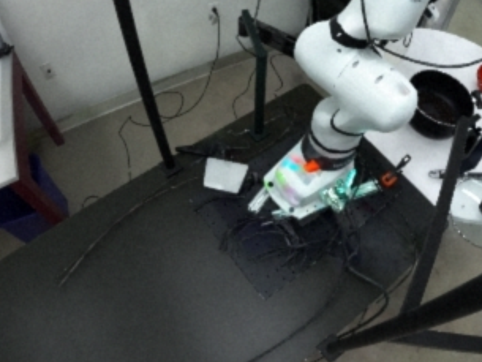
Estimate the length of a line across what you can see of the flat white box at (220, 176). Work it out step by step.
Physical size ~ 9.9 cm
Opposite edges: (205, 173), (244, 181)
Size in pixels = sqrt((244 - 205)**2 + (181 - 173)**2) = 40 px
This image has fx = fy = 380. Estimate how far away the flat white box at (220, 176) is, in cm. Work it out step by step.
Depth = focal length * physical size / size in pixels = 380 * 9.9 / 40 = 94.0 cm
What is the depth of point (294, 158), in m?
0.833
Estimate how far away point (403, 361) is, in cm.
139.0
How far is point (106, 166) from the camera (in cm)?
183.8
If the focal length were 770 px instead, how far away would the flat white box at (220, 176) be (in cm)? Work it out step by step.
Depth = focal length * physical size / size in pixels = 770 * 9.9 / 40 = 190.6 cm
